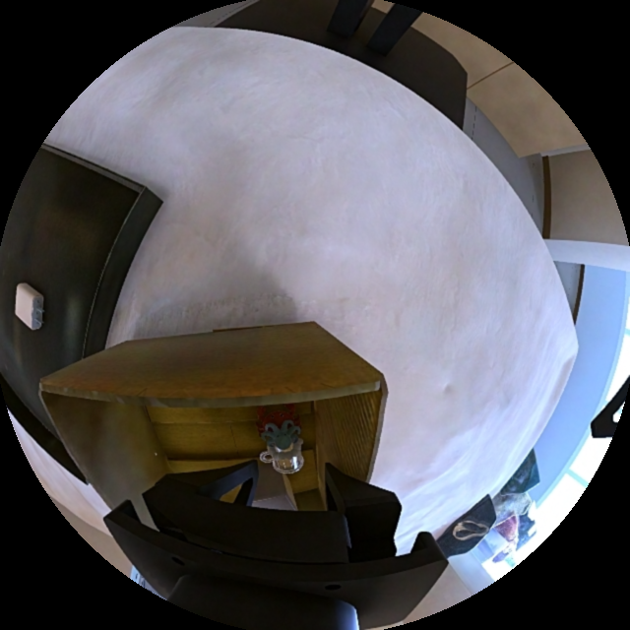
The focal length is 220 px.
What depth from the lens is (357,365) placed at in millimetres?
82

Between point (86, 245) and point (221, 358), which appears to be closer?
point (221, 358)

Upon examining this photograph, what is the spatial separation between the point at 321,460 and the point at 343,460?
6.5cm

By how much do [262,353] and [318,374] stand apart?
3.1 cm

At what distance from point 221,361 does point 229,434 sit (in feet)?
0.352

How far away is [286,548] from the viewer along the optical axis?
3.5cm

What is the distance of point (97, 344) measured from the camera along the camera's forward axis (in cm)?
11.6

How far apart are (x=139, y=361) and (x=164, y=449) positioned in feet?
0.411

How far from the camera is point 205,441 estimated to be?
0.146 metres

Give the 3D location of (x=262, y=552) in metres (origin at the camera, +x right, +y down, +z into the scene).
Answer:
(-0.014, 0.062, 0.033)

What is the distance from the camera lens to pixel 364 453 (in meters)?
0.083

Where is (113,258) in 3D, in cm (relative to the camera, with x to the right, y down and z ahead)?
(-13.6, -3.8, 10.3)

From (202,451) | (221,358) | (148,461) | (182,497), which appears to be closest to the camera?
(182,497)

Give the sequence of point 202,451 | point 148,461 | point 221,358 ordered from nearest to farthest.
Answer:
point 221,358 → point 148,461 → point 202,451

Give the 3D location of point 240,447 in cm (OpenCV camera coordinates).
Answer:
(-6.2, 11.1, 15.6)

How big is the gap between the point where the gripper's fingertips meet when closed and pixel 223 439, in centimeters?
6.5

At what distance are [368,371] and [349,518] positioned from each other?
0.054m

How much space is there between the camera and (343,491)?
65mm

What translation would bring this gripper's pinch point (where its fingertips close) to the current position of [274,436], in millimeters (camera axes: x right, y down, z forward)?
(-13, -16, 19)

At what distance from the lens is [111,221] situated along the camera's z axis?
0.381ft

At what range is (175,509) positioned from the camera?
0.042 meters

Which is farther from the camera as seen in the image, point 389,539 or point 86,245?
point 86,245

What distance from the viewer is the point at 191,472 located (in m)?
0.068

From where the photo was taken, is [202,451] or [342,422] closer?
[342,422]

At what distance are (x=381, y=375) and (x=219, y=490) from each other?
0.083 meters

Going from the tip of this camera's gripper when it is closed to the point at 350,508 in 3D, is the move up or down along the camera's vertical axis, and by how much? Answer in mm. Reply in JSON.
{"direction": "up", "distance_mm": 40}

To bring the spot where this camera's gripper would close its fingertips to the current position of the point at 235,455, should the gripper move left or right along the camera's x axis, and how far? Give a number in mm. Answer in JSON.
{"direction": "left", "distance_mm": 52}
